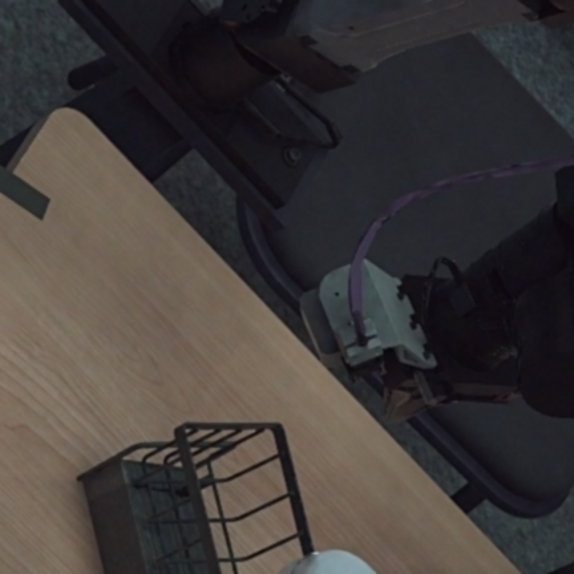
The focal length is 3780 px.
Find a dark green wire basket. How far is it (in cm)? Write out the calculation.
Location: (170, 513)
Edges: (93, 527), (295, 476)
Size in pixels = √((295 - 93)² + (527 - 476)²) = 208 px
Real size ≈ 13.4 cm
Distance = focal length · real size / size in pixels = 3780 · 13.4 / 208 = 243.5 cm
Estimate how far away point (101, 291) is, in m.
2.52
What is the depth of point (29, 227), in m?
2.49
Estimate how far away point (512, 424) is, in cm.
301.3
